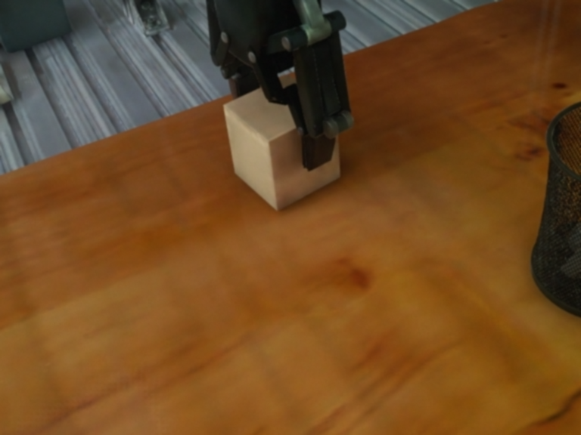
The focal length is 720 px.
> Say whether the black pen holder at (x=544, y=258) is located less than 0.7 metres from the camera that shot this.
Yes.
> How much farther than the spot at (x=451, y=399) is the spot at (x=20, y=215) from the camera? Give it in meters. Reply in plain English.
The extra depth of the spot at (x=20, y=215) over the spot at (x=451, y=399) is 0.146 metres.
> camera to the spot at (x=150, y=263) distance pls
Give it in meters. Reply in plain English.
Measured from the camera, the spot at (x=150, y=263) is 0.495 metres away.
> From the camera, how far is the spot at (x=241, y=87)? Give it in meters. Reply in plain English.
The distance from the camera to the spot at (x=241, y=87) is 0.529 metres.
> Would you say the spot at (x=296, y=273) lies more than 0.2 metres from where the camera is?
Yes.
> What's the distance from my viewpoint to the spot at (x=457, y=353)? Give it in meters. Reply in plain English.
Seen from the camera, the spot at (x=457, y=353) lies at a depth of 0.421 metres.
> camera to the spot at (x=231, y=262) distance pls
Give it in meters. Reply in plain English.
In this image, the depth of the spot at (x=231, y=262) is roughly 0.490 metres.
